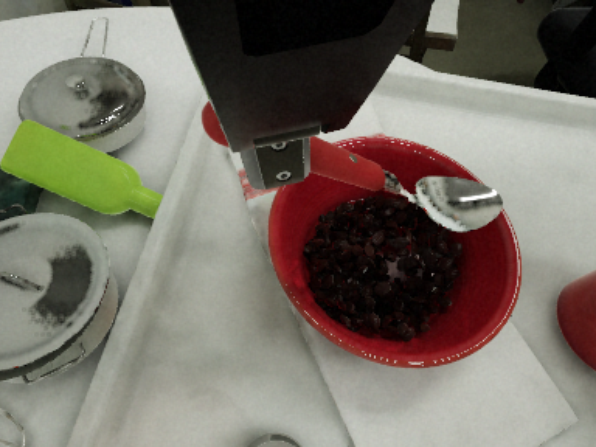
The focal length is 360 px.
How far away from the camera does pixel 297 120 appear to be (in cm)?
6.0

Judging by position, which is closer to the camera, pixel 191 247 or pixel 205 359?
pixel 205 359

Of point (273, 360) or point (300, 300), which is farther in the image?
point (273, 360)

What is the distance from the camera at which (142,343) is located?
0.779ft

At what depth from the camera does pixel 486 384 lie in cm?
24.2

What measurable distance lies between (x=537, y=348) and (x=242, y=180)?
0.867ft

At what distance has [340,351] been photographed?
24.6 cm

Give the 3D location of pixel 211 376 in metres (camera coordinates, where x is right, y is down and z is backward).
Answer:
(-0.056, 0.100, -0.237)

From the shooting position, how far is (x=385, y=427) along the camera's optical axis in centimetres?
22.5

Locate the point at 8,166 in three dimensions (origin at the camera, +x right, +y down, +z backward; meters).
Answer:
(-0.208, -0.041, -0.267)

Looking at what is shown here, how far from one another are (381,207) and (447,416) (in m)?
0.16

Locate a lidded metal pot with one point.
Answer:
(73, 348)

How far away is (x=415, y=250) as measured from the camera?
10.65 inches

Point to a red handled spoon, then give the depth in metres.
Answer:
[453, 210], 0.216 metres

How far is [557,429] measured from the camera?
23.0 cm

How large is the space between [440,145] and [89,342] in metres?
0.33

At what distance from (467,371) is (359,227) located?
0.13 metres

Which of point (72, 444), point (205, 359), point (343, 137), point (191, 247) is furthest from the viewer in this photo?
point (343, 137)

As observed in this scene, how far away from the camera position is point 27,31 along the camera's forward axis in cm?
39.6
